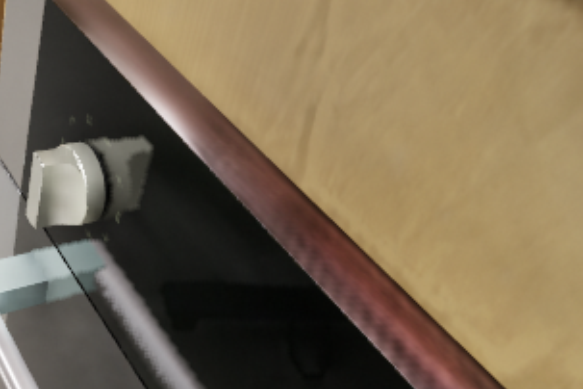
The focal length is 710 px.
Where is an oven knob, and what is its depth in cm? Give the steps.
Position in the image: (62, 199)
Edges: (62, 144), (69, 225)
Size in pixels = √((69 - 62)² + (225 - 144)²) = 81 px
Actual size ≈ 3.8 cm
Depth = focal length · actual size / size in pixels = 710 · 3.8 / 81 = 33.3 cm
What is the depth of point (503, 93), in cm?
18.9
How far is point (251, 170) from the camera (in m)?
0.259
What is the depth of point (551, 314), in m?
0.188
